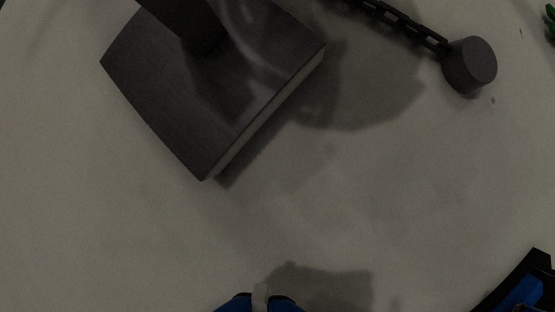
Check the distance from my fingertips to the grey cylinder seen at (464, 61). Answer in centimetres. approximately 14.1 centimetres
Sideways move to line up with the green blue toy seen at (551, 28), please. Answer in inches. right 8.8 inches
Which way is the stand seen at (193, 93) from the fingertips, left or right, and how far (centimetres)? left 4.7 centimetres
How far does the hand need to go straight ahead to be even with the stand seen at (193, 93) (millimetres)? approximately 25 millimetres
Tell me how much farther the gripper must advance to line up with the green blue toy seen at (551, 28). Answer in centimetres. approximately 3.7 centimetres
